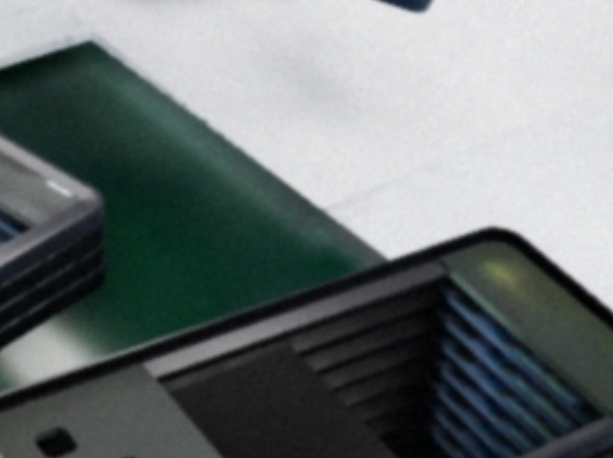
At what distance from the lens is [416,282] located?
0.390m

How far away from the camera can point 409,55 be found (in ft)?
1.926

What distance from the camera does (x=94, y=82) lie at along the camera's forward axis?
54.9 cm

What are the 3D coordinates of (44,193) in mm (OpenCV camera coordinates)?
(-79, -11, 440)

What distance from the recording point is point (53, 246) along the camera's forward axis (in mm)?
425

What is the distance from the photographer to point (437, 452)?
414mm

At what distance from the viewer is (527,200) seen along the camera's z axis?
51.6 centimetres

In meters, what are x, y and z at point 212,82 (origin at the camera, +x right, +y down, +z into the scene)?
(-0.035, -0.055, 0.546)

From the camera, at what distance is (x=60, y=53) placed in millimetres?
563

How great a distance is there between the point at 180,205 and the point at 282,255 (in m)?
0.041

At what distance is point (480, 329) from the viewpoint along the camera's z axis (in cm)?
39.0

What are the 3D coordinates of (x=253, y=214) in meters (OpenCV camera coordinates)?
(-0.018, -0.005, 0.495)

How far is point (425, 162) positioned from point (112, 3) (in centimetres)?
14.9

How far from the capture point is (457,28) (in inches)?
24.07
